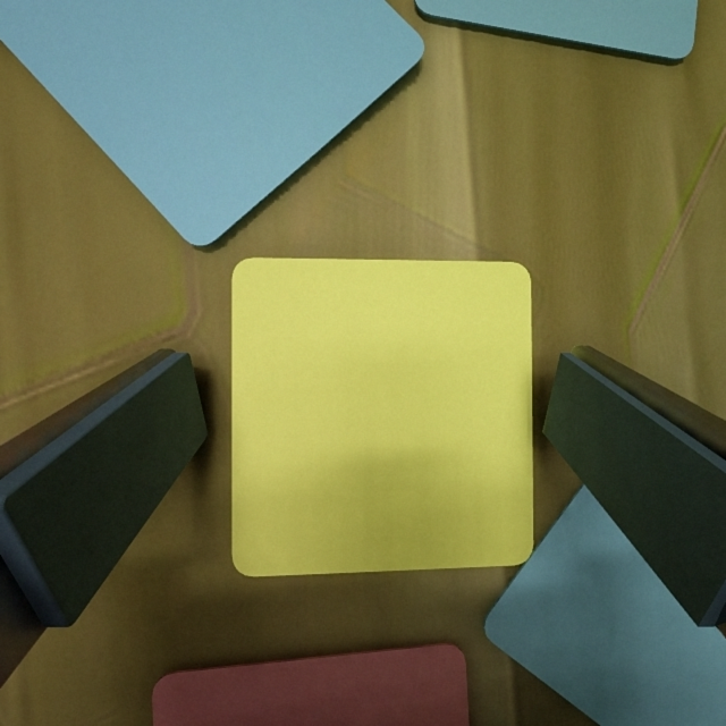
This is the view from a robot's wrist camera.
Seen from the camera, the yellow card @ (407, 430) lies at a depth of 8.8 centimeters.
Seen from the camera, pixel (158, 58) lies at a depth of 8.6 centimeters.
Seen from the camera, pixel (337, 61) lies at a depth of 8.7 centimeters.
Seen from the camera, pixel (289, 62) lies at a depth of 8.7 centimeters.
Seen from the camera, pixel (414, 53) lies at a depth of 8.7 centimeters.
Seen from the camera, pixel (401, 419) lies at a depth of 8.8 centimeters.
